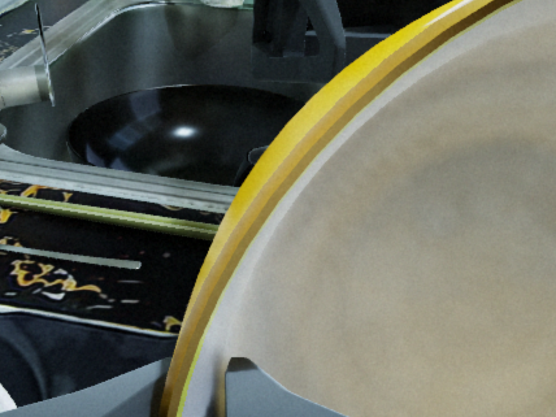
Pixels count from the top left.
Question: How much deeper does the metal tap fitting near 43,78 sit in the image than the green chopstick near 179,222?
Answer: 7.1 cm

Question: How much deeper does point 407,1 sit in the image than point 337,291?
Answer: 17.7 cm

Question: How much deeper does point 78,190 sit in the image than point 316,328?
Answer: 35.3 cm

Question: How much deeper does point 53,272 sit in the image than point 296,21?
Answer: 13.6 cm

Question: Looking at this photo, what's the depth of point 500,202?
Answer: 13.9 cm

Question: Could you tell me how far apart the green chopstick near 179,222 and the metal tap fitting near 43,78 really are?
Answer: 17.8 cm

